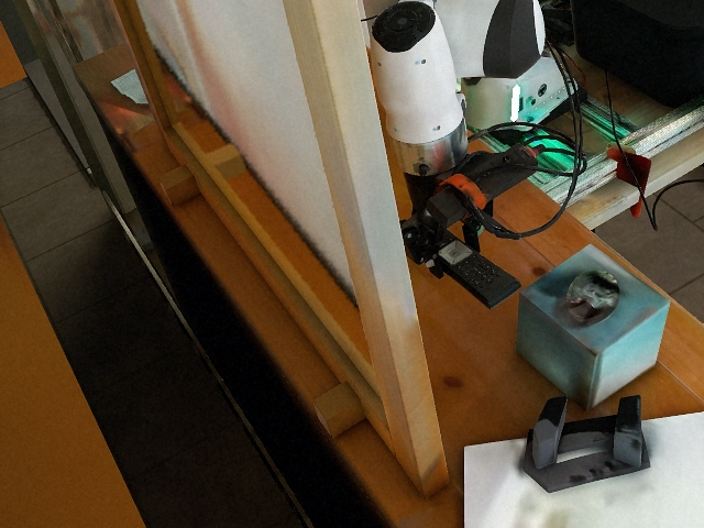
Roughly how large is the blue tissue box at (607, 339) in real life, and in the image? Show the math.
Real size ≈ 18.3 cm
Edges: (539, 279), (645, 372)
Size in pixels = √((645 - 539)² + (372 - 279)²) = 141 px
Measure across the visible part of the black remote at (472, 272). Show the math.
Real size ≈ 4.9 cm
Edges: (462, 287), (483, 256)
Size in pixels = √((483 - 462)² + (287 - 256)²) = 37 px
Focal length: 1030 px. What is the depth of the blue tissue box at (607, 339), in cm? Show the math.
Distance = focal length × real size / size in pixels = 1030 × 18.3 / 141 = 133.7 cm
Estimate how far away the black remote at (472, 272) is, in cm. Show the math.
Distance = focal length × real size / size in pixels = 1030 × 4.9 / 37 = 136.4 cm
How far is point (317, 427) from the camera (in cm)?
139.6
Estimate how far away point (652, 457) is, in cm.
120.7
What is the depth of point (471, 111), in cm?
183.1
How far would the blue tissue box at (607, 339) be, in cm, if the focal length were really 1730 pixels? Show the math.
Distance = focal length × real size / size in pixels = 1730 × 18.3 / 141 = 224.5 cm
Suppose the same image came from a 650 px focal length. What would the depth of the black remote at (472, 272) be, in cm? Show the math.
Distance = focal length × real size / size in pixels = 650 × 4.9 / 37 = 86.1 cm
